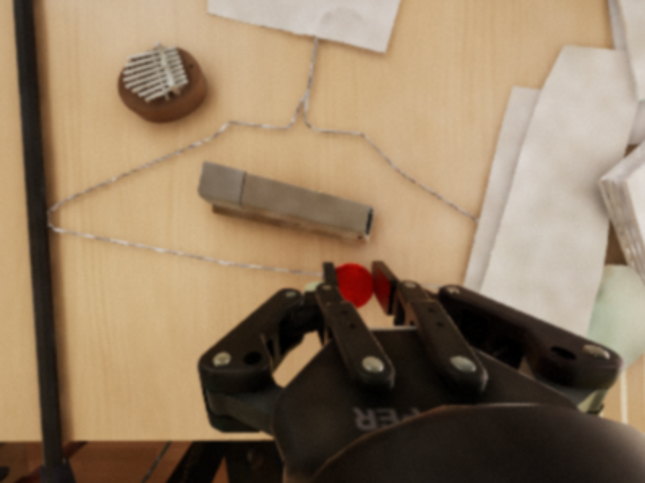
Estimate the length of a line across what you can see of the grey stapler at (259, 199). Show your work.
Actual span ~ 12.2 cm
Edge pixels: (199, 184), (371, 227)
Span in pixels = sqrt((371 - 199)**2 + (227 - 184)**2) = 177 px
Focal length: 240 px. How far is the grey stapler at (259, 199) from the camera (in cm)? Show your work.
Depth = focal length * actual span / span in pixels = 240 * 12.2 / 177 = 16.5 cm
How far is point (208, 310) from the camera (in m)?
0.215
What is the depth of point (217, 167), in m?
0.157
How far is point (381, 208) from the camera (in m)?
0.207
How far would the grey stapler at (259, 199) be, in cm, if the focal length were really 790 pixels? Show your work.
Depth = focal length * actual span / span in pixels = 790 * 12.2 / 177 = 54.5 cm
